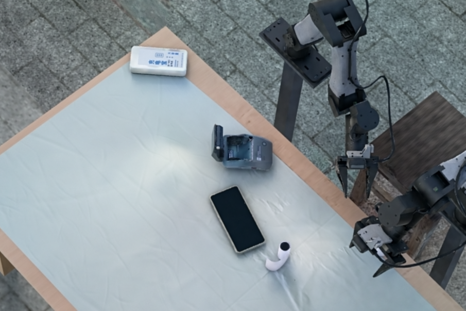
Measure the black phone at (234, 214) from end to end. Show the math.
Real size ~ 17.1 cm
Edge pixels: (223, 190), (252, 249)
Size in the image = sqrt((252 - 223)**2 + (249 - 190)**2) = 66 px
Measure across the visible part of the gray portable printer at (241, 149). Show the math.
Real size ~ 9.1 cm
Edge pixels: (236, 168), (246, 134)
Size in the image = sqrt((246 - 236)**2 + (168 - 134)**2) = 35 px
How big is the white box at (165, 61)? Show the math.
Real size ~ 14.6 cm
Edge pixels: (130, 59), (186, 63)
Size in the image = sqrt((186 - 130)**2 + (63 - 59)**2) = 56 px
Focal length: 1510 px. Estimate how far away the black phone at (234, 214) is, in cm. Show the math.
Depth = focal length * real size / size in the image = 1510 * 17.1 / 66 = 391.2 cm
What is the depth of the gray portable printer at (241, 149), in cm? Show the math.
Depth = focal length * real size / size in the image = 1510 * 9.1 / 35 = 392.6 cm
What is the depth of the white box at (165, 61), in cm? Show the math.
Depth = focal length * real size / size in the image = 1510 * 14.6 / 56 = 393.7 cm
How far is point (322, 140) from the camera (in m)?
4.410
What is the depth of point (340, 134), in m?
4.421
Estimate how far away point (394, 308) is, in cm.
362.7
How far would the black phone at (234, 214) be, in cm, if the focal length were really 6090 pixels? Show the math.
Depth = focal length * real size / size in the image = 6090 * 17.1 / 66 = 1577.9 cm
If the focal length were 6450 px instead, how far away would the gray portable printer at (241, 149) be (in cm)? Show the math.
Depth = focal length * real size / size in the image = 6450 * 9.1 / 35 = 1677.0 cm
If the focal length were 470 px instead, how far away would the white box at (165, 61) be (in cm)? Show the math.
Depth = focal length * real size / size in the image = 470 * 14.6 / 56 = 122.5 cm
